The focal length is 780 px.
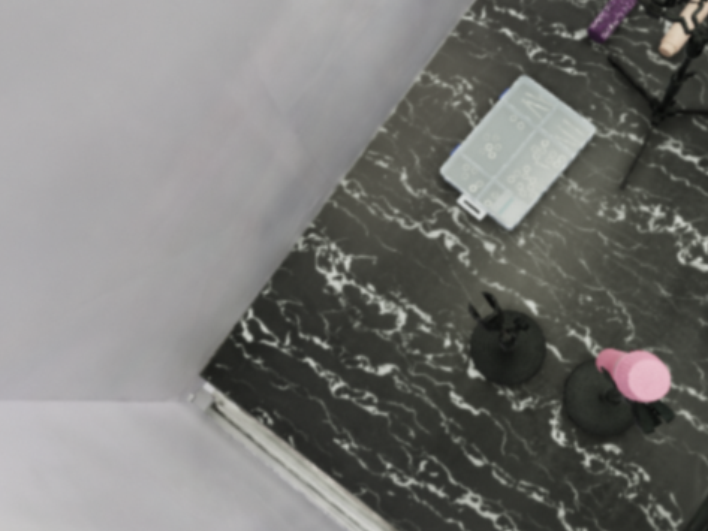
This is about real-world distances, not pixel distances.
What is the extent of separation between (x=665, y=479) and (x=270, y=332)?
0.62 meters

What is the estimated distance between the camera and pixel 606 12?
118.0 centimetres

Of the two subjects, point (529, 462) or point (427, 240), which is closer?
point (529, 462)

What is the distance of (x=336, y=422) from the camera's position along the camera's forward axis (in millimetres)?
1189

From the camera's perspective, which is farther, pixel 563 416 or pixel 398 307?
pixel 398 307

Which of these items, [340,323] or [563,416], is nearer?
[563,416]

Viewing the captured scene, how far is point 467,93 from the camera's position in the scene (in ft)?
4.06

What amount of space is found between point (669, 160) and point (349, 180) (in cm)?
49.4

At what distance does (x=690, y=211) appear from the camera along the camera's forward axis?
1139 millimetres

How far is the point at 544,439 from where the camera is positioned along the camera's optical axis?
112.5 cm

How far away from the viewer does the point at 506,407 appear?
1143mm

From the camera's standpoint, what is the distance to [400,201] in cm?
122.9

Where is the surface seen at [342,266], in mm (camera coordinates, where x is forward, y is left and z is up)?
(1229, 18, -2)

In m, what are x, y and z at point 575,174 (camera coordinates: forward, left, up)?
(1.182, -0.340, 0.140)

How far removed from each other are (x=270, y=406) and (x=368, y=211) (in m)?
0.34

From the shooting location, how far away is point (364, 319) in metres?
1.21

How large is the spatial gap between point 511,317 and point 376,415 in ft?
0.82
